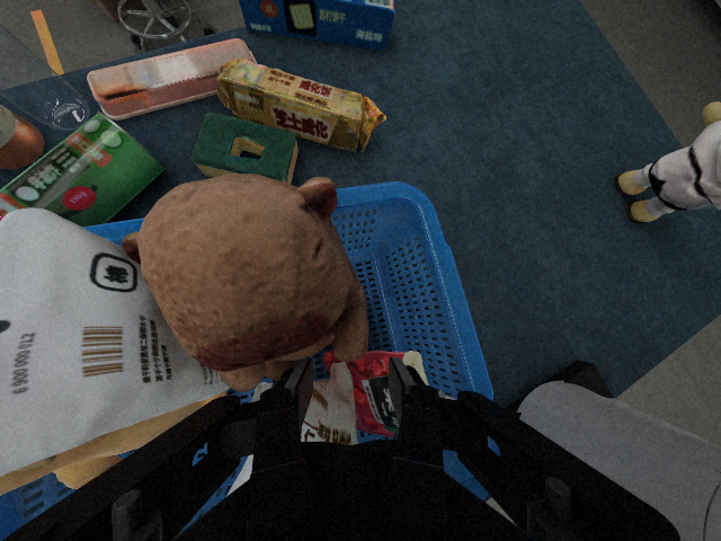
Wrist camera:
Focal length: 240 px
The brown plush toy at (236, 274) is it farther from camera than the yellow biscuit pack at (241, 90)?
No.
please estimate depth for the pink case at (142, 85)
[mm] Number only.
294
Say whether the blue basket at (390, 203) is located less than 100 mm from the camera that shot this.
No.
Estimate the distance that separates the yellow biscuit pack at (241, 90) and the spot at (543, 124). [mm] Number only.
448
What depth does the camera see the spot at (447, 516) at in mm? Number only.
53
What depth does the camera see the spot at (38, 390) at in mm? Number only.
102
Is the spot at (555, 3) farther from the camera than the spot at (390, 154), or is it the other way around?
spot at (555, 3)
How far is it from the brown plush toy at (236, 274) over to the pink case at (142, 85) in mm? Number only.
365
